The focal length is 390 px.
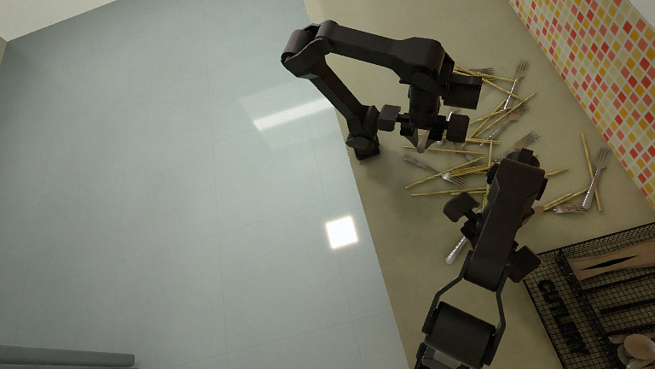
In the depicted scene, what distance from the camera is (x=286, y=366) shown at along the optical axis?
1691 mm

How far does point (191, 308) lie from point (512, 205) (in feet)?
5.792

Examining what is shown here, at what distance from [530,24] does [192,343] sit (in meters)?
1.863

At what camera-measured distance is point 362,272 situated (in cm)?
178.9

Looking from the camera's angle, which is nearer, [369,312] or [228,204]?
[369,312]

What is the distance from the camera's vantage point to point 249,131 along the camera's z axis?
231.7 centimetres

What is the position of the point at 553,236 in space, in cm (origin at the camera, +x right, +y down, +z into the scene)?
(49.9, 11.4, 85.2)

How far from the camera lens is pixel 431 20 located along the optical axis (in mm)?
1206

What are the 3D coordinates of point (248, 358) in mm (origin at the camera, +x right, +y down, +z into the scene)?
(-356, 783, 1742)

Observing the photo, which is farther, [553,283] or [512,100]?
[512,100]

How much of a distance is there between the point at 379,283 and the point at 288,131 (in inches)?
39.82

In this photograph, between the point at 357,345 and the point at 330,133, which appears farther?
the point at 330,133

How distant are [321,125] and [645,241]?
1638mm

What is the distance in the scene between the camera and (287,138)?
222.5cm

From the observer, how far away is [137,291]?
202.1cm

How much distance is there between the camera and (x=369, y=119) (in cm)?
90.0

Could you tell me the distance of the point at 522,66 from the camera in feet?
3.474
